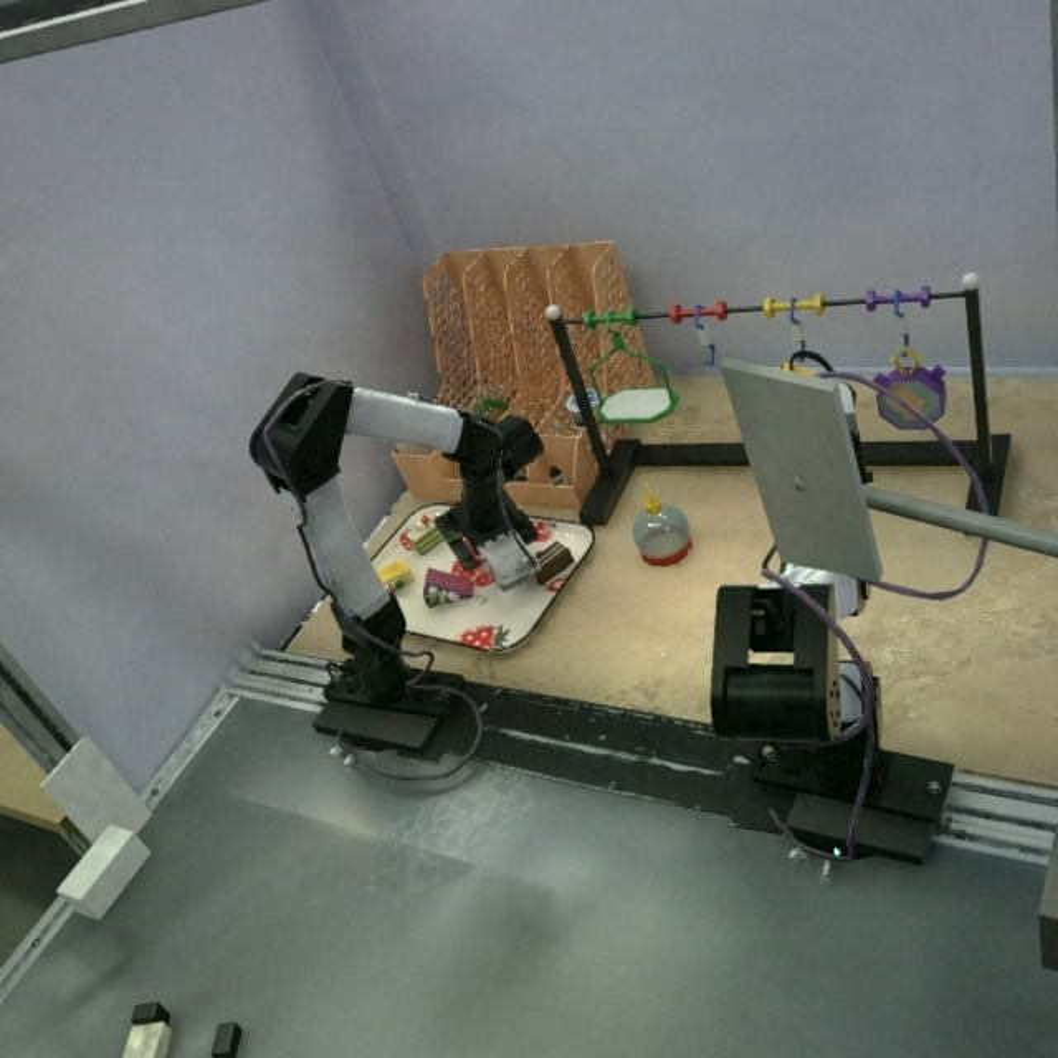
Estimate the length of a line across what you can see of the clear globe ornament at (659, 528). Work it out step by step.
Actual size ≈ 9.7 cm
Edge pixels: (646, 502), (676, 563)
Apparent size = √((676 − 646)² + (563 − 502)²) = 68 px
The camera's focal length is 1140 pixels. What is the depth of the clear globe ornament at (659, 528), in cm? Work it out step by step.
Depth = focal length × actual size / apparent size = 1140 × 9.7 / 68 = 162.6 cm
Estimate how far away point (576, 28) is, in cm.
162.7
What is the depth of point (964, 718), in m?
1.232
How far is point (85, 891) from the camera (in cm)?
137.0
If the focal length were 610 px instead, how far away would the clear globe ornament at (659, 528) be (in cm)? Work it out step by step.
Depth = focal length × actual size / apparent size = 610 × 9.7 / 68 = 87.0 cm
